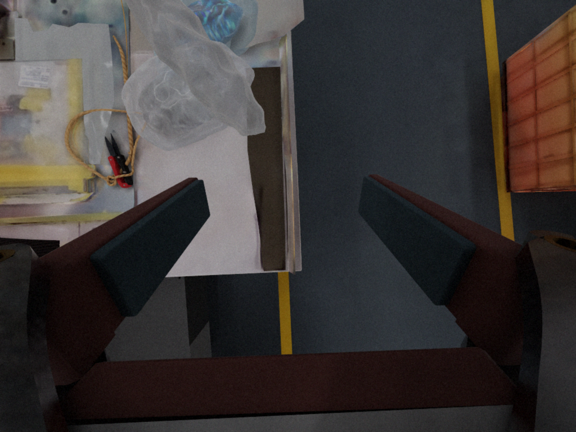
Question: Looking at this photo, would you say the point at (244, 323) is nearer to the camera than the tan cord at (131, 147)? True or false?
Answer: False.

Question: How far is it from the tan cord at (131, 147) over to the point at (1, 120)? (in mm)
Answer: 225 millimeters.

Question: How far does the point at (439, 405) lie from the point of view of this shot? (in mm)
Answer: 19 millimeters.

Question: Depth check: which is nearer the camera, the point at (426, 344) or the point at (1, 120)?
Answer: The point at (1, 120).

